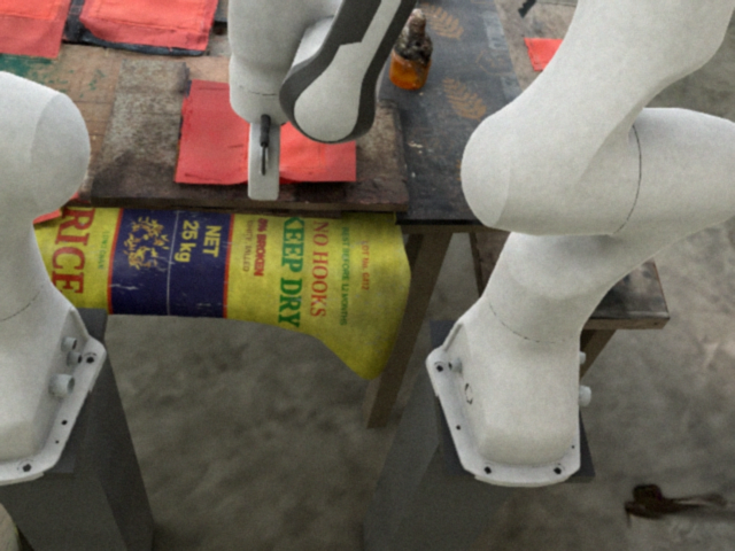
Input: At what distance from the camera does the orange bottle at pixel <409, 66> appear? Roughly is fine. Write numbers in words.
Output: forty-six inches
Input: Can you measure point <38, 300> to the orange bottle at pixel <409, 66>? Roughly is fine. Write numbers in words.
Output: twenty-seven inches
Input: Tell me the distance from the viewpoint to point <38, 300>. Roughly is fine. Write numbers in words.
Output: twenty-nine inches
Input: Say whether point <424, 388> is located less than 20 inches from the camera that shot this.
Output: no
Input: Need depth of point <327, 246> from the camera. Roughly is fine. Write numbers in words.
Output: forty inches
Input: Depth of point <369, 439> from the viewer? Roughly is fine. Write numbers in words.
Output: sixty-six inches
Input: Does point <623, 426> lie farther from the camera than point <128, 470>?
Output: yes
